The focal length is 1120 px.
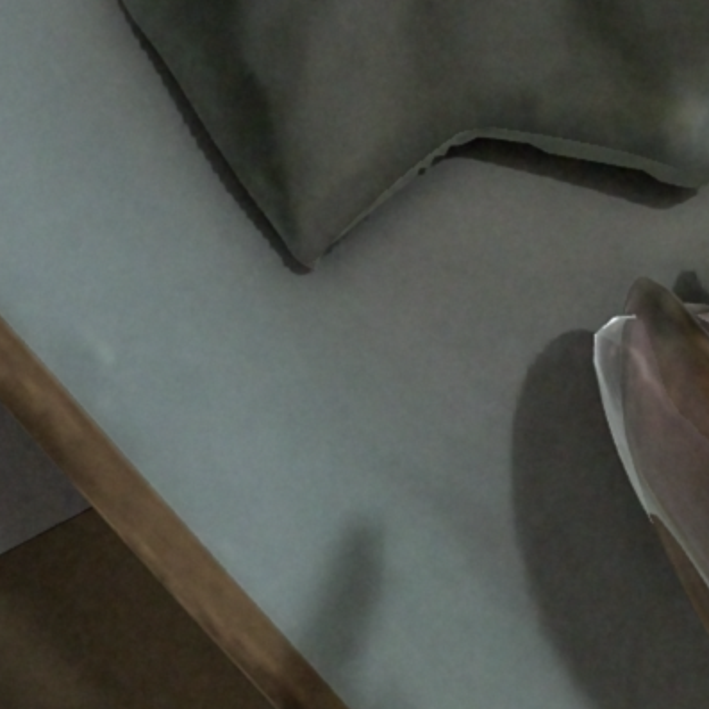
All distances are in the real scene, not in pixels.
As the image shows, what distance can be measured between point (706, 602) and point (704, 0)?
0.114 meters

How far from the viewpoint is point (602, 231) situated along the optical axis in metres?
0.254

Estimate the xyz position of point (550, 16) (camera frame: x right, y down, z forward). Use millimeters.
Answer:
(39, -67, 224)

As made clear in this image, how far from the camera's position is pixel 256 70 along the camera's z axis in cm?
22.7

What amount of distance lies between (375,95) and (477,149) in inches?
1.36

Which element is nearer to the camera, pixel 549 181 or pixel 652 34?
pixel 652 34

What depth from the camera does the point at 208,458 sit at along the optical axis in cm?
26.1

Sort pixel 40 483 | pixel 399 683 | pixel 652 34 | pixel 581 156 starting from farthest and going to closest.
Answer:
pixel 40 483 → pixel 399 683 → pixel 581 156 → pixel 652 34

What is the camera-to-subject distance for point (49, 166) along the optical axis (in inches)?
9.90

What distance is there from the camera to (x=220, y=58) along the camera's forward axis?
0.229 meters

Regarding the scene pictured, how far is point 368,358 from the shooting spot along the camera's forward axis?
258 millimetres

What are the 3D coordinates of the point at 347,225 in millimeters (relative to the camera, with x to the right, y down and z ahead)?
(-1, -28, 243)

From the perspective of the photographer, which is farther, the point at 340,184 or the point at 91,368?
the point at 91,368

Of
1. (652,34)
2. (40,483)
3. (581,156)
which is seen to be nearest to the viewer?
(652,34)

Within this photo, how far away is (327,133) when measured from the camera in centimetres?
22.9

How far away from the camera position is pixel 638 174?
0.828ft

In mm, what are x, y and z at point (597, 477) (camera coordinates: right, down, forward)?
(57, 29, 262)

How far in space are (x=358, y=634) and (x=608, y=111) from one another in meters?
0.133

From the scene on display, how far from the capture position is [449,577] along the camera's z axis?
265 millimetres

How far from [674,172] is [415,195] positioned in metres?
0.057

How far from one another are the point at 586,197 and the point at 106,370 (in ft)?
0.381

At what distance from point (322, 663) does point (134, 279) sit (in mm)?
101

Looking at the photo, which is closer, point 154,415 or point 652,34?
point 652,34
